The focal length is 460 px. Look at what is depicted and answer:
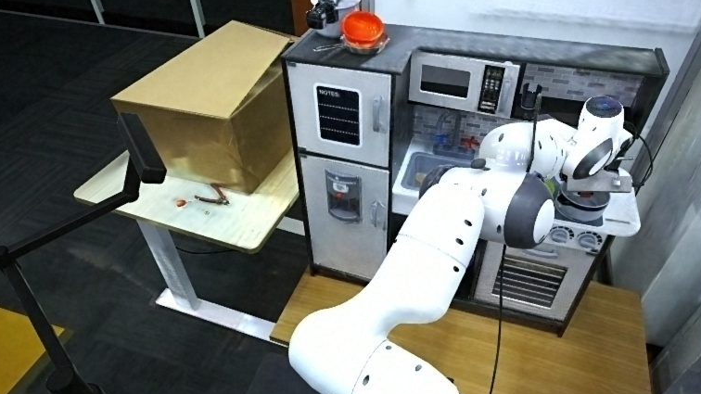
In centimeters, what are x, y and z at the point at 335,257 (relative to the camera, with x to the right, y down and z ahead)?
(-5.5, 21.6, 164.0)

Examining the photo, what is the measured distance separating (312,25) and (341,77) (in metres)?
0.155

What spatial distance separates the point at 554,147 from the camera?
2.556ft

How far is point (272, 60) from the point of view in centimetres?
165.3

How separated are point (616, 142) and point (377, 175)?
597 millimetres

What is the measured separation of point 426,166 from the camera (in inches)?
57.97

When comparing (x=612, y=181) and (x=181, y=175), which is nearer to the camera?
(x=612, y=181)

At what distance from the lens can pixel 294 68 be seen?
1.186 m

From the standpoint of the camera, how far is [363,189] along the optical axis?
4.512 feet

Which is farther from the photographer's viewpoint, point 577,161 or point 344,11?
point 344,11

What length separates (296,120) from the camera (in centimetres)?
129.8

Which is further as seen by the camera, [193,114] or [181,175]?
[181,175]

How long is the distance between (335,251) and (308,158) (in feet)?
1.319

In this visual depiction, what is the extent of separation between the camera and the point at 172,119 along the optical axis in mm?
1456

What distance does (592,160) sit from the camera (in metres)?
0.959

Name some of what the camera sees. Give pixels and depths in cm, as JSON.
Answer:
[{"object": "orange red bowl", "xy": [370, 30], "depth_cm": 122.0}, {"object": "microwave door", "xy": [435, 73], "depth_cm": 123.6}, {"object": "fridge door", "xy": [337, 214], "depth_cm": 145.6}, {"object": "faucet", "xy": [443, 118], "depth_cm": 132.5}]

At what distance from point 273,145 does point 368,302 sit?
1.125 metres

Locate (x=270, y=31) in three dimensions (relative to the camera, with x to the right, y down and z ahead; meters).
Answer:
(-0.326, -0.670, 1.865)
